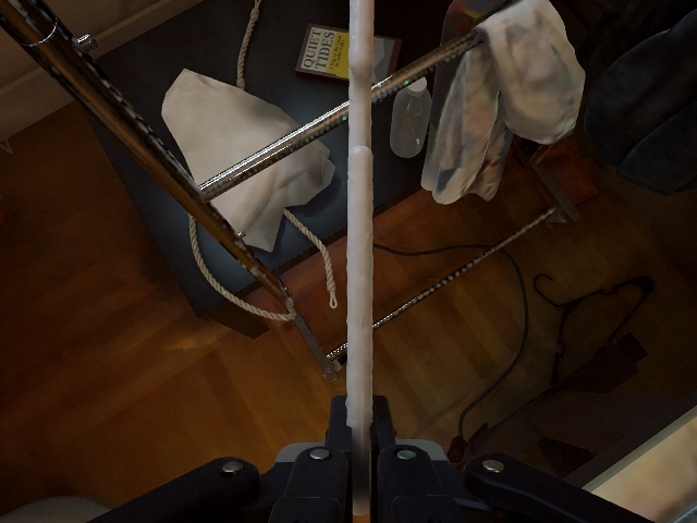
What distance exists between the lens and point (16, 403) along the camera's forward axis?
50.59 inches

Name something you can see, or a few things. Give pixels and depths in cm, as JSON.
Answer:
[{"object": "water bottle", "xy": [412, 138], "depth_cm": 83.4}, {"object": "white hanger", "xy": [362, 196], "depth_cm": 13.5}, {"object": "clothes rack", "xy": [45, 38], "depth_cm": 24.4}]

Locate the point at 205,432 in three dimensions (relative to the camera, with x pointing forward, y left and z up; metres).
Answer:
(1.254, 0.357, -0.424)

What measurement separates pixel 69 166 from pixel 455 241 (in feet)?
3.631

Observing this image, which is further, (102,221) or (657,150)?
(102,221)

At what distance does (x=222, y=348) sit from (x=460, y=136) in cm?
87.8

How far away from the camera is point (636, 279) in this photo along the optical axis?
1300mm

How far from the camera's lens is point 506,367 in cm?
126.7

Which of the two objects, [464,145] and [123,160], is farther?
[123,160]

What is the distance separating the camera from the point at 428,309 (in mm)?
1306

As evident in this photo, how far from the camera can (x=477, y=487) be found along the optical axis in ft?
0.337

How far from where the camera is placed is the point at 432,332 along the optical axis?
1292mm

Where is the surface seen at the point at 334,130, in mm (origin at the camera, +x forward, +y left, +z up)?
(936, 25, 244)

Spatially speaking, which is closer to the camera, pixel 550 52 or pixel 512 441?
pixel 550 52

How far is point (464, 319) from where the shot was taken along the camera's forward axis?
1.298 meters

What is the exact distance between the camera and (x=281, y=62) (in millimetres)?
972

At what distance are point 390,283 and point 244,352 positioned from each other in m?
0.418

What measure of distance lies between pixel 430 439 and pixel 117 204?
41.24 inches
